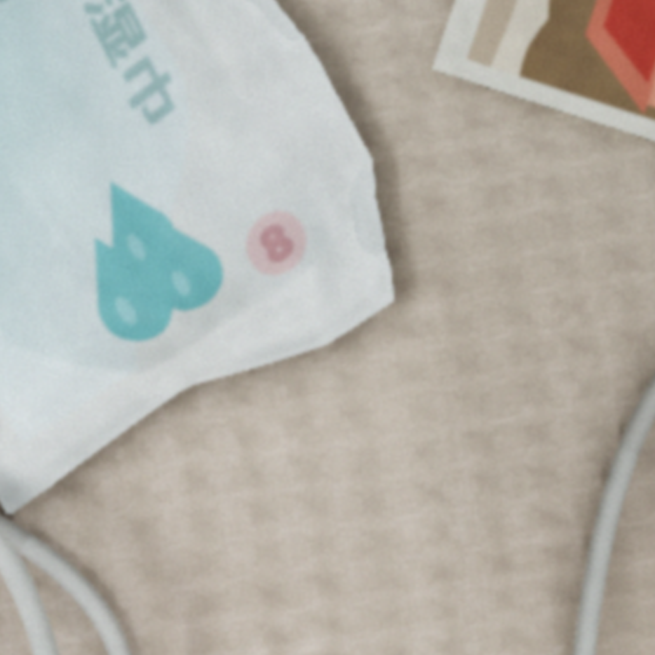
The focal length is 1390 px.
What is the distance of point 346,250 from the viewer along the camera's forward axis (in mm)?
258

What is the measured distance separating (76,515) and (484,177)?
0.10 m

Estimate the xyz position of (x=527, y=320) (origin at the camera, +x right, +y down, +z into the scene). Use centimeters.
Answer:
(3.8, -0.1, 26.9)

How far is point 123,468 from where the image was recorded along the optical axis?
0.27 m

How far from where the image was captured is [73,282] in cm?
25.0

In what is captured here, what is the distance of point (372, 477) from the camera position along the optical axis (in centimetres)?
26.8

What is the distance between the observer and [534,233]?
0.27 metres

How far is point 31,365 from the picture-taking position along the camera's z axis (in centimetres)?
25.4

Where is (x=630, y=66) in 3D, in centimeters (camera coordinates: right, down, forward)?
(5.8, -5.0, 26.7)

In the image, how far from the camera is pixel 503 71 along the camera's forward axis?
0.874 feet

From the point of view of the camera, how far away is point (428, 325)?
26.8 centimetres

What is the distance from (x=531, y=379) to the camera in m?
0.27

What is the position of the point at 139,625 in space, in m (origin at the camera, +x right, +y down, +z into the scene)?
(-0.036, 0.057, 0.266)
